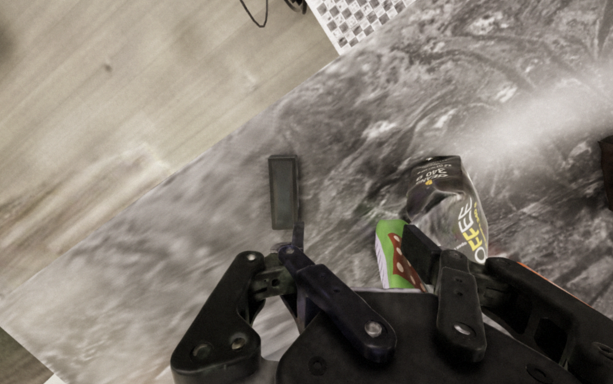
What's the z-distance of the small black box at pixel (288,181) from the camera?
34.9 centimetres from the camera.

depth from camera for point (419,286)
28.4 centimetres or so.

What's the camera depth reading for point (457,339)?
Somewhere near 6.5 centimetres.

